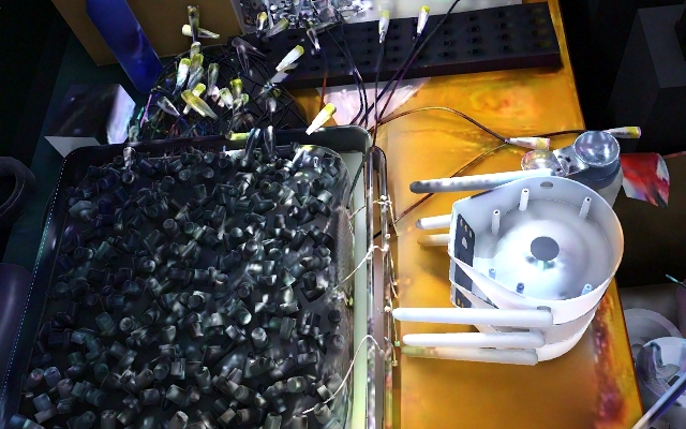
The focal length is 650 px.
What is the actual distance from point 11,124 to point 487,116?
69.7 centimetres

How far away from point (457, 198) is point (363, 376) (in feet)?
0.838

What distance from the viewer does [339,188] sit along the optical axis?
2.383ft

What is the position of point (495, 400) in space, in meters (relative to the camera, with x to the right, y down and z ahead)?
(0.158, 0.192, 0.667)

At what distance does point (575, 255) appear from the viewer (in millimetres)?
572

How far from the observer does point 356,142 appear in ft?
2.561

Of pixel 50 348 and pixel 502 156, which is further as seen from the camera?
pixel 502 156

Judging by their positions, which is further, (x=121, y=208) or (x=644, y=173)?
(x=644, y=173)

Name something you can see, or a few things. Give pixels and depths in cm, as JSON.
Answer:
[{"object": "dark blue bar", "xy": [136, 44], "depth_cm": 88.0}, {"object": "white round housing", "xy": [503, 268], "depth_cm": 59.2}]

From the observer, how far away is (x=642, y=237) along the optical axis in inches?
42.99

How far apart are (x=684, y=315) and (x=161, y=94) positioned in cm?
87.3

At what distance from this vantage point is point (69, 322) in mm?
687

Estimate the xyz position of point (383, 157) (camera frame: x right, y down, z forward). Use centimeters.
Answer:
(4.9, -7.0, 78.6)

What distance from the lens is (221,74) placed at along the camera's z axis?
0.897m

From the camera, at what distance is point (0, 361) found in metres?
0.752

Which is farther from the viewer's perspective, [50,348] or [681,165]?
[681,165]

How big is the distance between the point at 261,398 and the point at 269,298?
10.3 cm

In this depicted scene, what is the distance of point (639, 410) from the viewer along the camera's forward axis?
2.103 ft
